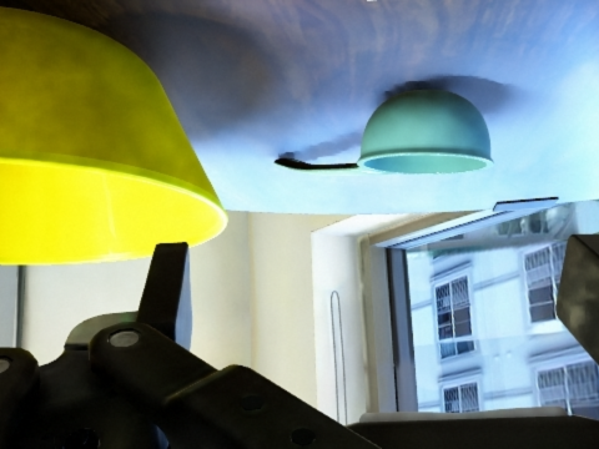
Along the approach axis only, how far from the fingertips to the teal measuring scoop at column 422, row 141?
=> 134 mm
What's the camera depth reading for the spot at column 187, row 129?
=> 367 mm
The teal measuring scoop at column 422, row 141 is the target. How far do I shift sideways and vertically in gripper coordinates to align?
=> 50 mm to the right, 12 mm down
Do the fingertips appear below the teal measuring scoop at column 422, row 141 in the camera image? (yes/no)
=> yes
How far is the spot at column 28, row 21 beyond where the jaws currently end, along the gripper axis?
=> 90 mm
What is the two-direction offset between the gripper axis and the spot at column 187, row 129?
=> 56 mm to the left, 24 mm down
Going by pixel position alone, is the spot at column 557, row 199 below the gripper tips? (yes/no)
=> no
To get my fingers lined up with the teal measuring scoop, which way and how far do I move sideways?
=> 50 mm to the right
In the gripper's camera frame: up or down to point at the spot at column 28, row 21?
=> up
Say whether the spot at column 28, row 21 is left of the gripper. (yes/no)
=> yes
